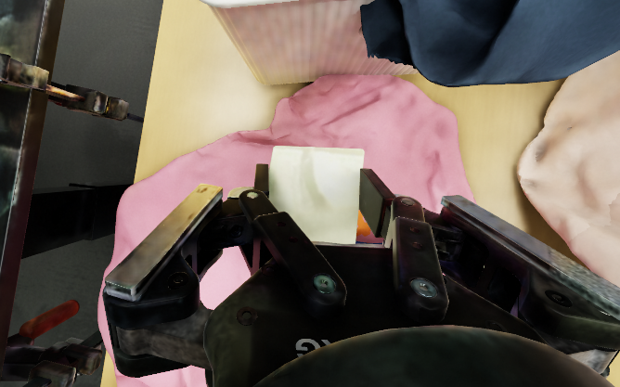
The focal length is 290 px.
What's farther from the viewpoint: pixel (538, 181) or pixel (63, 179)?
Pixel (63, 179)
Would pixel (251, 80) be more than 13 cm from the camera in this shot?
Yes
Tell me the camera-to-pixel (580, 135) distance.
25.0 cm
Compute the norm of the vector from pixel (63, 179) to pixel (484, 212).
134.7 cm
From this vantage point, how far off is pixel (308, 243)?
9.3 cm
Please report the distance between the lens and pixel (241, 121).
27.9 cm
